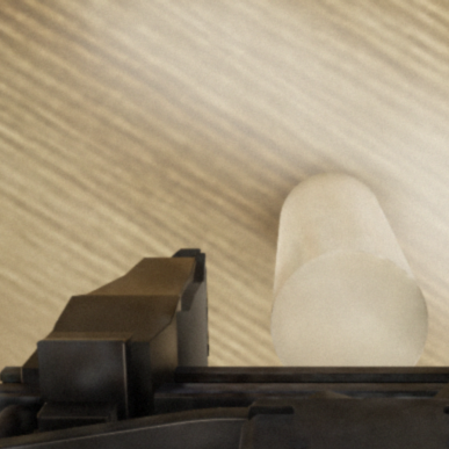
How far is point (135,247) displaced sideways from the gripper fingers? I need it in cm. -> It comes to 5.5 cm left.
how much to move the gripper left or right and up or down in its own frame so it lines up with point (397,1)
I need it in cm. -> It's 2.0 cm right and 6.1 cm up.
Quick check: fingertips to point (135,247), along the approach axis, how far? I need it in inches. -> I'd say 3.5 in.
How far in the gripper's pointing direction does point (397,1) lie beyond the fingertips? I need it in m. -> It's 0.087 m.
